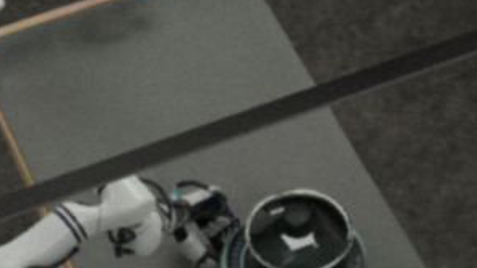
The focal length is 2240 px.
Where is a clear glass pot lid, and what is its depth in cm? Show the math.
Position in the image: (310, 220)
Edge pixels: (244, 232), (351, 232)
Size in the image = 351 - 244 = 107 px
Physical size ≈ 19.2 cm
Depth = focal length × physical size / size in the image = 2240 × 19.2 / 107 = 401.9 cm
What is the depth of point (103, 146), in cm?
440.8
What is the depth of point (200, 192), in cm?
410.3
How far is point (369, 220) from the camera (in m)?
4.252
